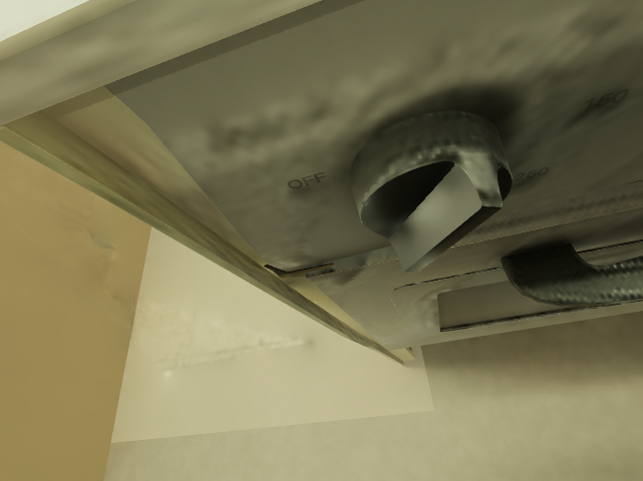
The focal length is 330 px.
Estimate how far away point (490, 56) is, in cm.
6.4
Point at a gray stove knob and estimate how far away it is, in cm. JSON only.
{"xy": [443, 161], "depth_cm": 7.0}
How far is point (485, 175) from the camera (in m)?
0.07
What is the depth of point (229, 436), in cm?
66.7
